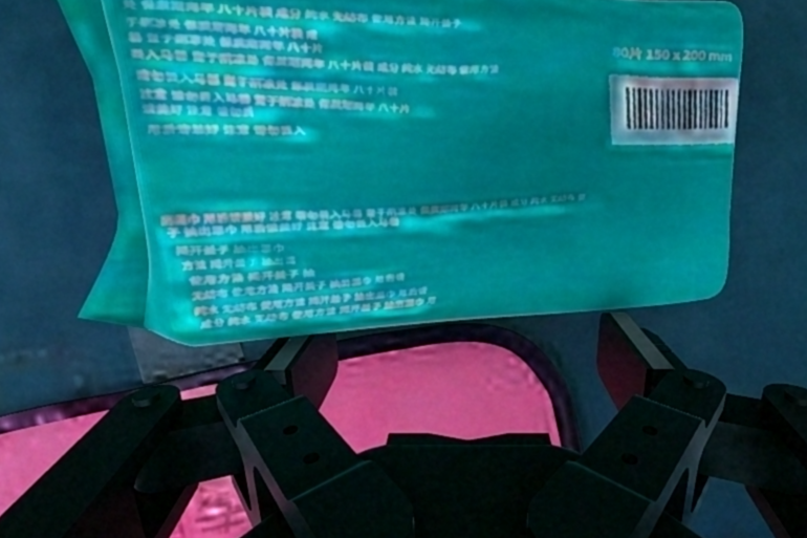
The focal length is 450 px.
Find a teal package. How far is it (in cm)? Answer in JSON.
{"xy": [519, 172], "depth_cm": 12.5}
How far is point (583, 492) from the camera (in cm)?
6.1
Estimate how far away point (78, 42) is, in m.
0.12
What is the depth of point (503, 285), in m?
0.13
